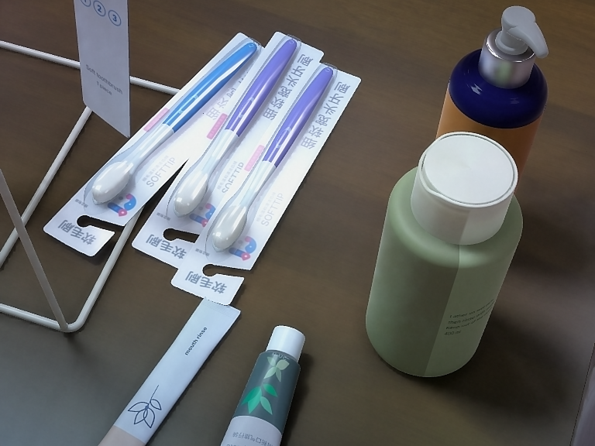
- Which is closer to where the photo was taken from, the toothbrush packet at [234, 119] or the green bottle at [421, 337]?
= green bottle
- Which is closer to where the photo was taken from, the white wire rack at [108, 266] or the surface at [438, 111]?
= white wire rack at [108, 266]
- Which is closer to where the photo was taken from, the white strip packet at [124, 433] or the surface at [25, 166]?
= white strip packet at [124, 433]
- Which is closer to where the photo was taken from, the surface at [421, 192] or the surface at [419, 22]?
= surface at [421, 192]
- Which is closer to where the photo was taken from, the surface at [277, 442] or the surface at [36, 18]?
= surface at [277, 442]
